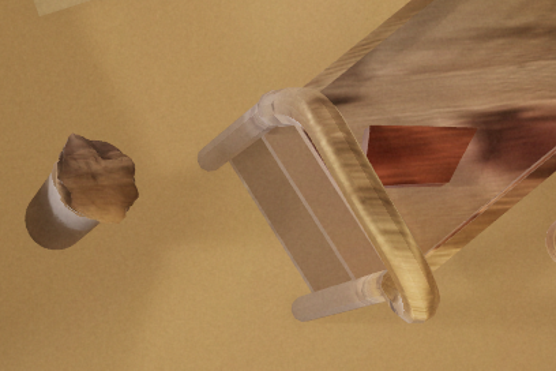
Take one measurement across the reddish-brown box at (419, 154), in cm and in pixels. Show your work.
Real size ≈ 6.4 cm
Endpoints: (419, 125), (419, 186)
Size in pixels = 186 - 125 = 61 px
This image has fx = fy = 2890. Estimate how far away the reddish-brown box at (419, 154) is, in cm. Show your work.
Depth = focal length · real size / size in pixels = 2890 · 6.4 / 61 = 303.2 cm
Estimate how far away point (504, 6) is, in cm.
308.2
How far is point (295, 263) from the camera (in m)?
3.580
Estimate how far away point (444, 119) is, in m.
3.057
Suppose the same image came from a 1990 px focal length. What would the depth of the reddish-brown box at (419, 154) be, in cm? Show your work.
Depth = focal length · real size / size in pixels = 1990 · 6.4 / 61 = 208.8 cm
